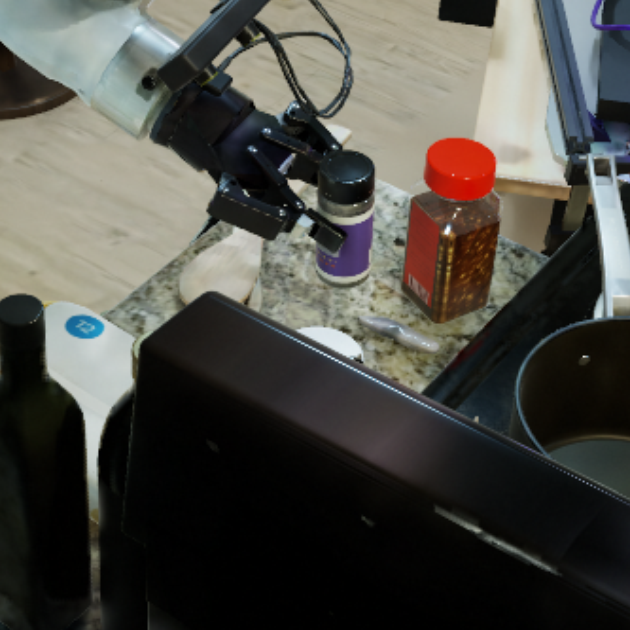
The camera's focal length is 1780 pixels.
**Question:** Let me know the depth of the red capped spice jar at (453, 233). (Unit: meters)
**Answer:** About 1.39 m from the camera.

**Question:** Depth reading at the point at (305, 129) (meters)?
**Answer:** The camera is 1.46 m from the point at (305, 129).

**Question:** Which object lies further away from the lens, the purple spice jar at (326, 265) or the dark oil bottle at (14, 525)?
**Answer:** The purple spice jar is deeper.

**Question:** Is the gap between the camera and the point at (169, 44) smaller than 0.59 m? Return a boolean.
**Answer:** False

**Question:** What distance is the point at (506, 227) from the camera at (meters)?
**Answer:** The depth is 2.93 m.

**Question:** What depth would a depth sensor at the camera report for the point at (163, 273) (meters)?
**Answer:** It's about 1.49 m away.

**Question:** How far back from the lens is the point at (35, 526) (meters)?
**Answer:** That's 1.12 m.

**Question:** Judging from the image, how far is the dark oil bottle at (14, 525) from the purple spice jar at (326, 265) (meters)?
**Answer:** About 0.40 m, straight-line.

